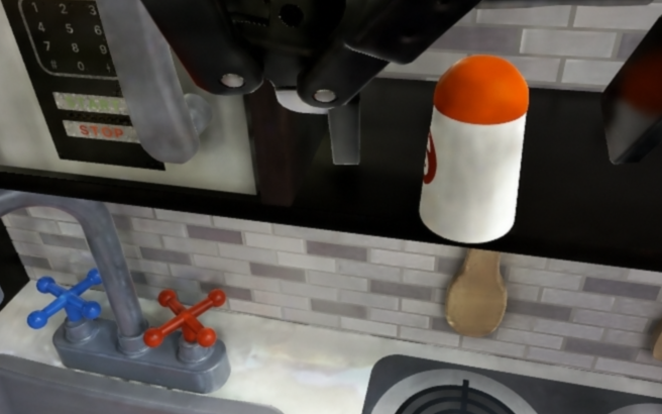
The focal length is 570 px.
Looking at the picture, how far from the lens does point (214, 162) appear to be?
0.715ft

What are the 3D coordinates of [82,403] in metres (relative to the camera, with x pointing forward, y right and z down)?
(0.407, -0.177, 0.140)

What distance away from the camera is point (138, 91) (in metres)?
0.172

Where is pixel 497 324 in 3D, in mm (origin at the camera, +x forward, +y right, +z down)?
(385, 112, 79)

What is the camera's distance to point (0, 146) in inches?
9.49

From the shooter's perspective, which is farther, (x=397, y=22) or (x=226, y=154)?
(x=226, y=154)

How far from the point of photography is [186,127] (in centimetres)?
18.2

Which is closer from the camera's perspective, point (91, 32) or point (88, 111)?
point (91, 32)

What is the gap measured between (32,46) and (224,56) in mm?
139

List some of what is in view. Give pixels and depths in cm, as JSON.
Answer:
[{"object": "faucet", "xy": [94, 214], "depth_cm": 33.2}, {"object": "red cross-shaped tap knob", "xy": [185, 315], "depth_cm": 37.4}, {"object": "blue cross tap", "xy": [46, 286], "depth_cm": 40.3}, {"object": "white shaker", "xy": [464, 152], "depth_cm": 17.7}, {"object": "wooden utensil", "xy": [486, 299], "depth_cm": 37.2}]

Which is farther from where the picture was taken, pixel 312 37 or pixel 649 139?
pixel 649 139

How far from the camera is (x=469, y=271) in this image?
36.1 cm

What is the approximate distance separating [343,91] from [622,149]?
8.1 cm

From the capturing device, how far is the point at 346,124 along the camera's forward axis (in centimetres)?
13.6

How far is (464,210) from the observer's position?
187mm

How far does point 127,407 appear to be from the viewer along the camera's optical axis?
39.4cm

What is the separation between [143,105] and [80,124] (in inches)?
2.44

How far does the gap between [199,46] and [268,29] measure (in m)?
0.016
